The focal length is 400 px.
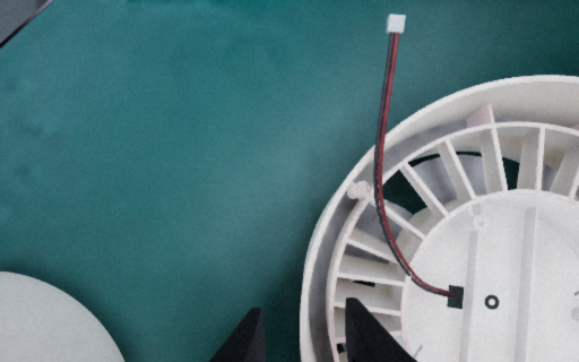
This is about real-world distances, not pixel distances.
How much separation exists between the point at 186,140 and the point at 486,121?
121 mm

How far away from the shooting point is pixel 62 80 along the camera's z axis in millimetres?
181

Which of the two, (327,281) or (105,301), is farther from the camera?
(105,301)

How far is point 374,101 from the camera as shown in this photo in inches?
6.99

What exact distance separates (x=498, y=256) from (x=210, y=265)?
0.115m

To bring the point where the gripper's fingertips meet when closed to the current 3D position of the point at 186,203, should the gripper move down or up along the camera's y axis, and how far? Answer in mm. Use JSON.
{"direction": "up", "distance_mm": 29}

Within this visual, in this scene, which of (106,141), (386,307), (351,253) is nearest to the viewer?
(386,307)

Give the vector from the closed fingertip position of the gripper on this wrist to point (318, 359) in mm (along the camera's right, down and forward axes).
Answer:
(6, 23, 28)

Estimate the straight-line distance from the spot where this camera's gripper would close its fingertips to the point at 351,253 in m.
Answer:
0.048

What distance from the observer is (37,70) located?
0.596 feet

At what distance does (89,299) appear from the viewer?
17.1 cm

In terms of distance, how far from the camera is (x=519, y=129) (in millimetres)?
133

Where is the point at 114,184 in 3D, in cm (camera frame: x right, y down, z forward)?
(-7.8, 0.2, 17.6)

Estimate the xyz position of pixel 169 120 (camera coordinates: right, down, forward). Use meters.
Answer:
(-0.054, -0.027, 0.178)

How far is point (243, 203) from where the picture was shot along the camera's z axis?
17.4cm

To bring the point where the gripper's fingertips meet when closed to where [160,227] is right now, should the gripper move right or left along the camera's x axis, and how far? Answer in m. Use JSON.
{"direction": "left", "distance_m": 0.061}

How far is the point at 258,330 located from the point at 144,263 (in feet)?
0.301

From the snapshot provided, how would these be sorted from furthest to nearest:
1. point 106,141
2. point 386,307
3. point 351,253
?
1. point 106,141
2. point 351,253
3. point 386,307

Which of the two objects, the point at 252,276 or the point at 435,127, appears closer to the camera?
the point at 435,127

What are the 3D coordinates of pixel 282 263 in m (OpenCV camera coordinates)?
(-0.003, 0.035, 0.171)

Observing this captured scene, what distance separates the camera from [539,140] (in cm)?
12.7

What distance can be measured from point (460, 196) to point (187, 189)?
0.364 ft

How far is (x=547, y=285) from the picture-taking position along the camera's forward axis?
0.145 meters

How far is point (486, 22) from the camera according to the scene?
181mm

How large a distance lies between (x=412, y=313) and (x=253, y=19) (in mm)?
143

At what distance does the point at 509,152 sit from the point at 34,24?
0.219 metres
